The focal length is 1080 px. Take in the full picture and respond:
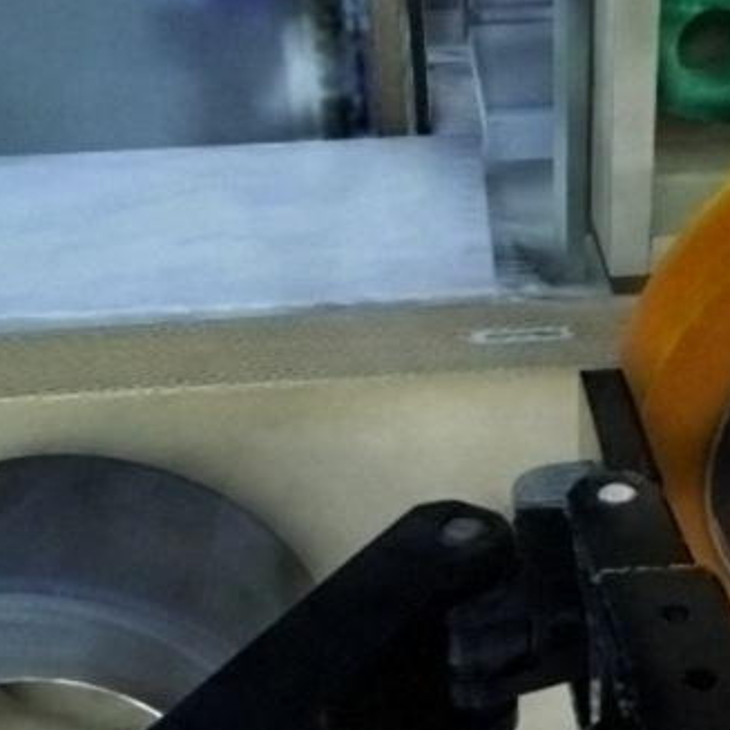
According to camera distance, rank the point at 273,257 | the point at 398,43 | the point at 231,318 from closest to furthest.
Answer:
the point at 231,318 < the point at 273,257 < the point at 398,43

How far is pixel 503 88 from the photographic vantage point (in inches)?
17.94

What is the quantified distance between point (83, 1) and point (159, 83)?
0.140ft

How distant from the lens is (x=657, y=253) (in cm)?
32.4

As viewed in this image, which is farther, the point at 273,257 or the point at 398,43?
the point at 398,43

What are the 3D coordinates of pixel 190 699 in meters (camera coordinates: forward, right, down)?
(0.098, -0.015, 0.030)

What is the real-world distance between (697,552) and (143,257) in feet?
0.758

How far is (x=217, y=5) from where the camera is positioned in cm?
45.6

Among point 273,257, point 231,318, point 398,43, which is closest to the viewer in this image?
point 231,318

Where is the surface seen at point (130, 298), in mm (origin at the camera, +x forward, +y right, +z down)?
(327, -68, -20)

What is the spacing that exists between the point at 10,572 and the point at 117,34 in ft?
0.936

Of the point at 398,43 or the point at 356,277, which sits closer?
the point at 356,277

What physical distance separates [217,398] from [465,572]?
0.554ft

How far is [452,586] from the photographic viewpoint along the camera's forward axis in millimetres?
112

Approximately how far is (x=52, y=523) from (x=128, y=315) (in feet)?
0.257

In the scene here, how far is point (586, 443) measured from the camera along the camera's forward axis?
0.157 m

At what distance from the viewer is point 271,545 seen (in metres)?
0.289

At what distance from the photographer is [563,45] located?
1.100 ft

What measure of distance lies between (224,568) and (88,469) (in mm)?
43

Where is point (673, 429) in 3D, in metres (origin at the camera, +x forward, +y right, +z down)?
(0.151, 0.044, 0.009)

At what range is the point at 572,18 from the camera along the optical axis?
0.322 meters

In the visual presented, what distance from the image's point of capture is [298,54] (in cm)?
46.4

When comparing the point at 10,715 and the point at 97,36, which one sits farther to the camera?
the point at 97,36
